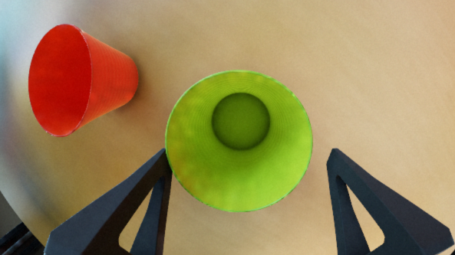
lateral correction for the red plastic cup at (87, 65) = left
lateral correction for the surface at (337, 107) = right
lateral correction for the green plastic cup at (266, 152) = right
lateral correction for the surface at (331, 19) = right
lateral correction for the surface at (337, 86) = right
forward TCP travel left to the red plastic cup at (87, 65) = 0.08 metres
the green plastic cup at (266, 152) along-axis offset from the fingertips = 0.04 metres
